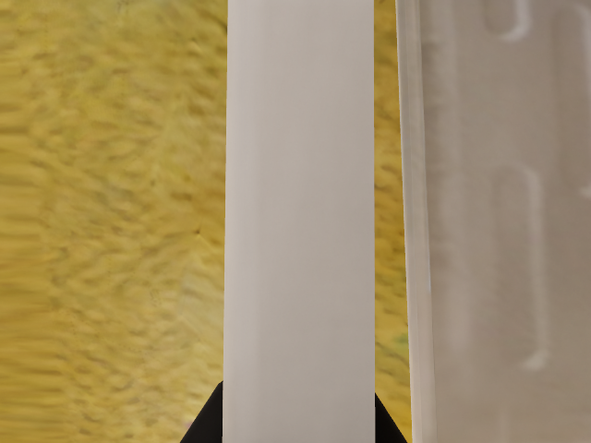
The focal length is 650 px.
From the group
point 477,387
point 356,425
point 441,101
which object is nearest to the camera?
point 356,425

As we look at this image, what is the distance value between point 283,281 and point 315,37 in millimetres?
34

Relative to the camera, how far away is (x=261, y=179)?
0.09 m

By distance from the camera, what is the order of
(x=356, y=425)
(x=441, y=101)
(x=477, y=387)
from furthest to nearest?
(x=441, y=101), (x=477, y=387), (x=356, y=425)

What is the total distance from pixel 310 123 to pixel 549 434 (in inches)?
12.56

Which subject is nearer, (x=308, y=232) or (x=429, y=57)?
(x=308, y=232)

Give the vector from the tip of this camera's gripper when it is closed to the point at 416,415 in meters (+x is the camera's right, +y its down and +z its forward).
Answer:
(0.066, 0.072, 0.234)

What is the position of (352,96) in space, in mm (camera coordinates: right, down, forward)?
(8, -17, 89)

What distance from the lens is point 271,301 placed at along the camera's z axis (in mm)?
89

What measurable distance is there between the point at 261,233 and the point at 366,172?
1.7cm

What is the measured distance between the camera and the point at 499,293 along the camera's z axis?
0.36 metres

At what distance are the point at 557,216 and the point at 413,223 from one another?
0.08 meters

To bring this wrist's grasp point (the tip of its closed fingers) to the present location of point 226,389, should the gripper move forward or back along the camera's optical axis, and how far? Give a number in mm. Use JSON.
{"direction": "back", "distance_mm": 31}

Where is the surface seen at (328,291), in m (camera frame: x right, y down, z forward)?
(0.004, 0.009, 0.088)

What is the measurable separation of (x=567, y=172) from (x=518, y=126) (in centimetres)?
3.8

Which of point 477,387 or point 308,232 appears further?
point 477,387

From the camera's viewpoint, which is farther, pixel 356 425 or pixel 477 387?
pixel 477 387

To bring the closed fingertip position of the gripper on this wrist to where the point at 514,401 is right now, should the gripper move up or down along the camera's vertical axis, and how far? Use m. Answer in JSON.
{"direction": "down", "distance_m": 0.064}

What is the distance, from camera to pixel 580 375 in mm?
354

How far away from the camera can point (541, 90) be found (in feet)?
1.26

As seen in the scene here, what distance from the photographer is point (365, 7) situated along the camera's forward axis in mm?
89

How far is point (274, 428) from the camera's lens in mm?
88

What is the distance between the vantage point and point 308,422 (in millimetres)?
87

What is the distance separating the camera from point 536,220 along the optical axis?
1.215 ft

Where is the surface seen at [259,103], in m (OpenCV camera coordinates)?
(-0.005, -0.016, 0.091)

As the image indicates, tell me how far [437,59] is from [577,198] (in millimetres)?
115

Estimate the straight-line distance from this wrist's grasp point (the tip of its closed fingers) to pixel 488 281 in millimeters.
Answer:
267
